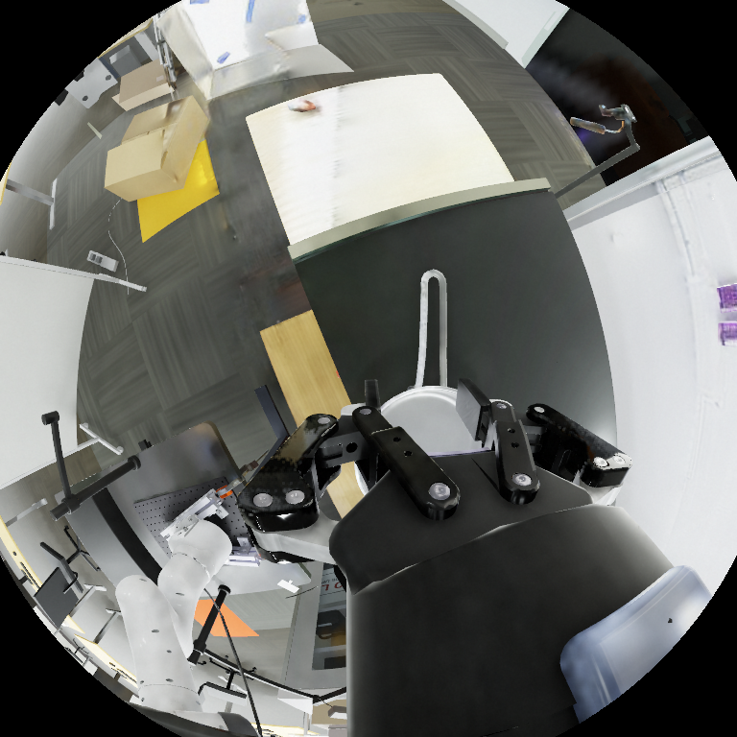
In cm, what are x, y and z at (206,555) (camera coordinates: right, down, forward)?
(-40.7, 47.0, 52.7)

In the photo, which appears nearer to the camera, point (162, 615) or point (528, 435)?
point (528, 435)

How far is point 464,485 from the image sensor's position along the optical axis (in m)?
0.077

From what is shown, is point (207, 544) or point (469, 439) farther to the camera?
point (207, 544)

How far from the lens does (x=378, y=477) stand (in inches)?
3.88

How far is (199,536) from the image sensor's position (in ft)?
1.844

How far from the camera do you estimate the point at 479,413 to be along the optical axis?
131 mm

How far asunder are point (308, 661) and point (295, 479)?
1403mm

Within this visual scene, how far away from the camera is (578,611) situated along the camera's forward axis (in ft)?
0.059

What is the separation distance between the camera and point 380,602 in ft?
0.120

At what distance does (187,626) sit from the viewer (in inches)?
13.49

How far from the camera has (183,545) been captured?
51.5 cm

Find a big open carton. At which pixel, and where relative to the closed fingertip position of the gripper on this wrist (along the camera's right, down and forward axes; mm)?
(157, 160), offset (-1209, -1179, 806)

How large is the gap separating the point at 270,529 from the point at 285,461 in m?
0.024

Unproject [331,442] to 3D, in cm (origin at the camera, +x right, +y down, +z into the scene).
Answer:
(-1.5, 3.0, 11.2)

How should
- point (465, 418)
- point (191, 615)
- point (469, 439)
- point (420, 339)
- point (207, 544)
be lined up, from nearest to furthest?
point (465, 418)
point (420, 339)
point (469, 439)
point (191, 615)
point (207, 544)

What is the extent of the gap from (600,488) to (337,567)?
0.306 feet

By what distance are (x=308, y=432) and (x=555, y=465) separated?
107 millimetres
